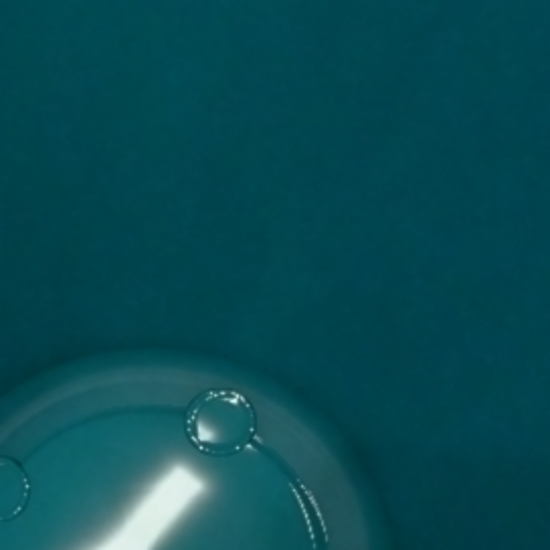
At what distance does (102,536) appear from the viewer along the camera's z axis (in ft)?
0.496

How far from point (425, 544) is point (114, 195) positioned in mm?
152

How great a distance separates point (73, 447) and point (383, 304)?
0.138 metres

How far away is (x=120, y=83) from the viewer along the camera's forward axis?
3.41 inches

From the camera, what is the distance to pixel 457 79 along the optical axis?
0.068m

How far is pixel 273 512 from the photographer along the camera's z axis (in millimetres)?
166

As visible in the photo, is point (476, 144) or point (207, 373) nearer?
point (476, 144)

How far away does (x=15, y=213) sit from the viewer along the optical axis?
10.9 cm

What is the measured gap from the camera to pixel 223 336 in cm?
17.4

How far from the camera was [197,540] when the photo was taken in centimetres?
15.6

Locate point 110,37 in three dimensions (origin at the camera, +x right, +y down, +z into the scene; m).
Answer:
(-0.031, -0.048, 0.077)

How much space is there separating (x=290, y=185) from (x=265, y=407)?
0.116 metres

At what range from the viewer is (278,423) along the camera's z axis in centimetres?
18.8

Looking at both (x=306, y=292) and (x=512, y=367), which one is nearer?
(x=512, y=367)

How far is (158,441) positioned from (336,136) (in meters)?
0.143

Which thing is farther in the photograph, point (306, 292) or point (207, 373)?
point (207, 373)

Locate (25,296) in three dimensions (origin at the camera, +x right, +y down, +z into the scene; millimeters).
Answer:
(-83, 9, 136)

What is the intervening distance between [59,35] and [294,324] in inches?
4.35

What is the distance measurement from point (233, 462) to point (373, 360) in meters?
0.078

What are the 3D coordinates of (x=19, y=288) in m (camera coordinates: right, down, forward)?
(-0.083, 0.006, 0.132)

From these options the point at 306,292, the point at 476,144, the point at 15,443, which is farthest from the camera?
the point at 15,443

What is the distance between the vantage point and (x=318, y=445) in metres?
0.184

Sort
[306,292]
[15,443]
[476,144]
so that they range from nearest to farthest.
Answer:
[476,144], [306,292], [15,443]
